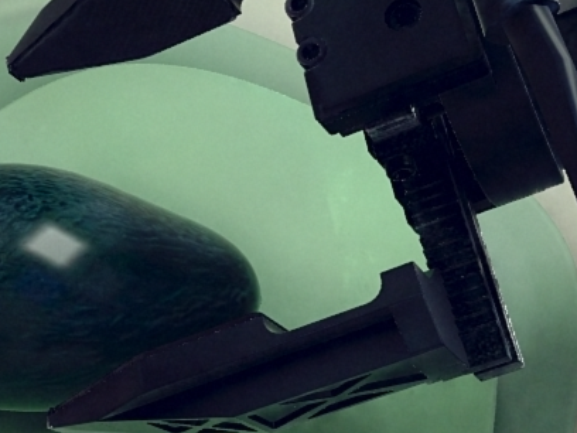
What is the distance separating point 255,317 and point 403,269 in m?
0.028

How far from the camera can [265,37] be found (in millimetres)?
341

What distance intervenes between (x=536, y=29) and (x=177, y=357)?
0.105 metres

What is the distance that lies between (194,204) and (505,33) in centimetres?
19.4

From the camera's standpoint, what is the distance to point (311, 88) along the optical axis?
0.184 m

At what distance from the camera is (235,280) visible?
0.259 meters

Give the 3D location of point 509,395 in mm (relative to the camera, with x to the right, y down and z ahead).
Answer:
(60, 48, 294)

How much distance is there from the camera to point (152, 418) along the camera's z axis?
198 mm

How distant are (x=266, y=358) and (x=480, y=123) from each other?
0.055 meters

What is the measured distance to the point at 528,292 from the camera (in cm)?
31.0

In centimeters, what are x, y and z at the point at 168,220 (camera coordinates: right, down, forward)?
(-2.8, 0.1, 25.4)

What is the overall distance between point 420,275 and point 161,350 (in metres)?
0.049

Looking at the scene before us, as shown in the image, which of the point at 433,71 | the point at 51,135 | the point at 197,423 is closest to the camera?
the point at 433,71

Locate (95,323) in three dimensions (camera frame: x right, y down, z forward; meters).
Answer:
(-0.041, 0.023, 0.230)

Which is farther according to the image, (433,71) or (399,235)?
(399,235)

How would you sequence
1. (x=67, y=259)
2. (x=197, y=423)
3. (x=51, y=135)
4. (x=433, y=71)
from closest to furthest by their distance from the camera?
(x=433, y=71) → (x=197, y=423) → (x=67, y=259) → (x=51, y=135)

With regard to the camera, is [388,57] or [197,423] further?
[197,423]

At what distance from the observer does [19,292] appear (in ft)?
0.729

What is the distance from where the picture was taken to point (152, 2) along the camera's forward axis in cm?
23.7

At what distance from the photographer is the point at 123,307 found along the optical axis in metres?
0.233

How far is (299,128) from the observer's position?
0.319m

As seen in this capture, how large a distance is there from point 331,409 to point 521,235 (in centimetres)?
13.4
